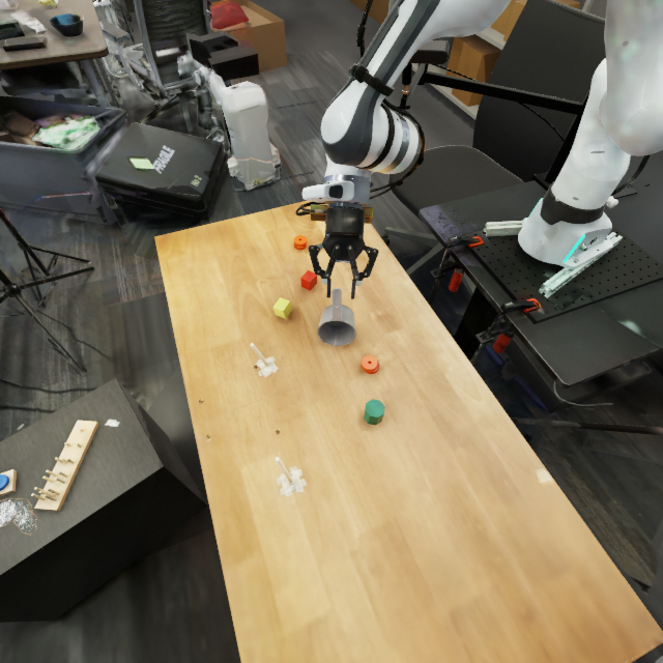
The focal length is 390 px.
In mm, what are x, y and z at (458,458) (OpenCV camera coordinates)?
(242, 242, 741)

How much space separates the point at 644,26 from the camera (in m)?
0.57

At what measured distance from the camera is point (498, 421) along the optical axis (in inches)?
30.96

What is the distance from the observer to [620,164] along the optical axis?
0.75 metres

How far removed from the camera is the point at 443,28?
52.1 cm

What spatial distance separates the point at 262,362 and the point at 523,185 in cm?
94.2

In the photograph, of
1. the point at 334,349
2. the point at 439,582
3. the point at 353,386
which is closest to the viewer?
the point at 439,582

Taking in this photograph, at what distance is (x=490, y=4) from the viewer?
516mm

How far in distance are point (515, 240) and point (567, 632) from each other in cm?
81.5

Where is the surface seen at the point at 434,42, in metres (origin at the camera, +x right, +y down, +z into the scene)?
(0.227, -0.636, 0.856)

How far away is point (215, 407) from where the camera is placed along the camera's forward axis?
79.6 cm

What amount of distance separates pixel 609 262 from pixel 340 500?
86.2 centimetres

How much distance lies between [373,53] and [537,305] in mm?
616

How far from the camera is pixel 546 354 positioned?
0.81 m

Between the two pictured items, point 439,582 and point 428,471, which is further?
point 428,471

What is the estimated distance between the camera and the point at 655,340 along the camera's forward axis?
32.94 inches

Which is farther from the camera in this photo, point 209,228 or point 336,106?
point 209,228
